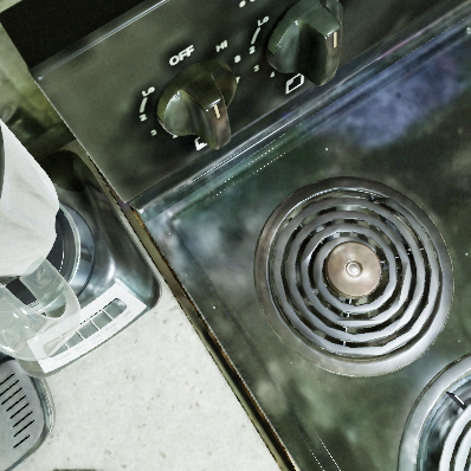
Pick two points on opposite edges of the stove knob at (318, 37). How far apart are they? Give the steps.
Actual size ≈ 3.6 cm
Edges: (278, 22), (341, 46)
Size in the image = sqrt((341 - 278)^2 + (46 - 22)^2) = 67 px
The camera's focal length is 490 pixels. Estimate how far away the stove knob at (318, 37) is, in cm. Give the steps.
Depth = focal length * actual size / size in the image = 490 * 3.6 / 67 = 26.3 cm
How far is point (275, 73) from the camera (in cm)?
30.8
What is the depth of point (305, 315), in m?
0.45
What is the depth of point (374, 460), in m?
0.43
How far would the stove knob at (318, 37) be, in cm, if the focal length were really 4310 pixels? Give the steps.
Depth = focal length * actual size / size in the image = 4310 * 3.6 / 67 = 231.6 cm
